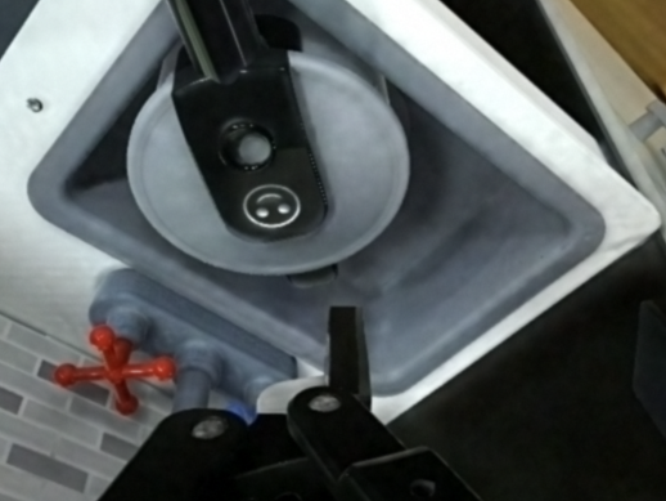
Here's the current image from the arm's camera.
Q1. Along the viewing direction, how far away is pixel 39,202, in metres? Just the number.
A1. 0.403

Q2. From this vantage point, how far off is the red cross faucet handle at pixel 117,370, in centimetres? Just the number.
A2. 40.0

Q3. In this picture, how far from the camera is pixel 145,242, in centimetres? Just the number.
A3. 42.6

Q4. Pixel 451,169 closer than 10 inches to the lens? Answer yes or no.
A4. No.

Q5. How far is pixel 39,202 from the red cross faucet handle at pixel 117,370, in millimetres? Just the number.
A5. 92

